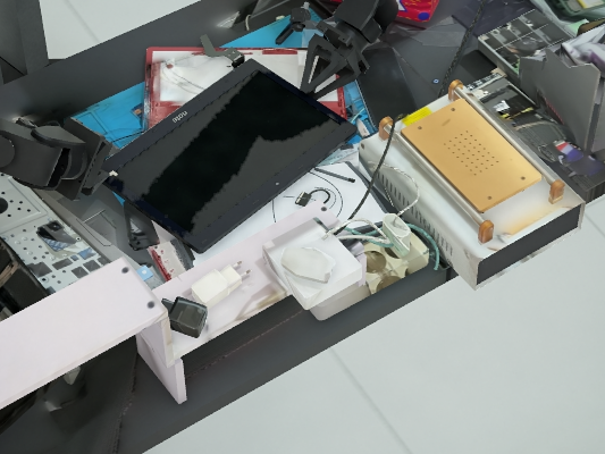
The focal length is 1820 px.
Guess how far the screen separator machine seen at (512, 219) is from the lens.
2.5 m
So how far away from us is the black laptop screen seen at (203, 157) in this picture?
2.7 m
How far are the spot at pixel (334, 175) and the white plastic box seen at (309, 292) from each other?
0.3 m
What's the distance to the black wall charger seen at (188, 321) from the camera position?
2.4 m
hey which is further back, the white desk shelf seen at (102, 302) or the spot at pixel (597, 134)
the spot at pixel (597, 134)
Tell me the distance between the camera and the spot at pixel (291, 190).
2.7 m
